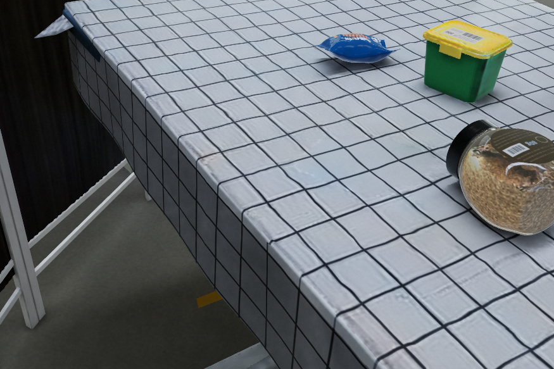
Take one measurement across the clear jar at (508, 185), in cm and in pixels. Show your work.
Real span ≈ 8.7 cm
Endpoints: (479, 215), (552, 142)
Span in pixels = √((552 - 479)² + (215 - 142)²) = 103 px
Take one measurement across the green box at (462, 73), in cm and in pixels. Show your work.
Real span ≈ 8.7 cm
Endpoints: (424, 69), (497, 77)
Span in pixels = √((497 - 424)² + (77 - 69)²) = 73 px
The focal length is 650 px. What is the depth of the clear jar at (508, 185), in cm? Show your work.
Depth = focal length × real span / span in pixels = 650 × 8.7 / 103 = 54.9 cm
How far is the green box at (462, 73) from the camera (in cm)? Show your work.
Depth = focal length × real span / span in pixels = 650 × 8.7 / 73 = 77.5 cm
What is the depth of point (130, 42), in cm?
84.2
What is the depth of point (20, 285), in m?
1.298
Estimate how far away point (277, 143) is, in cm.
65.8
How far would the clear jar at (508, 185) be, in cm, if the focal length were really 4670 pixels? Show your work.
Depth = focal length × real span / span in pixels = 4670 × 8.7 / 103 = 394.5 cm
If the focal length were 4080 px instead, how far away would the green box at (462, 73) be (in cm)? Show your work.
Depth = focal length × real span / span in pixels = 4080 × 8.7 / 73 = 486.2 cm
